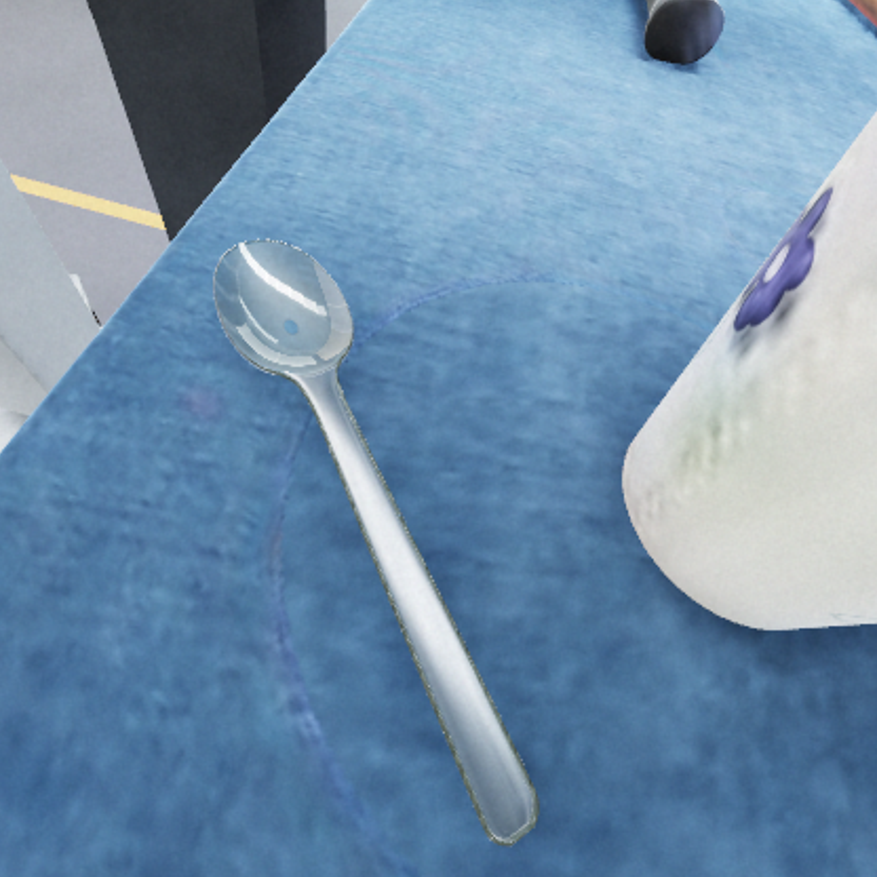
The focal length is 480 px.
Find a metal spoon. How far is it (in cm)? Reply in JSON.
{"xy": [291, 287], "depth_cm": 12.5}
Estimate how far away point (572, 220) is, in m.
0.166
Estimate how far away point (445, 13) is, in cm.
24.5
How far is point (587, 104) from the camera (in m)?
0.216
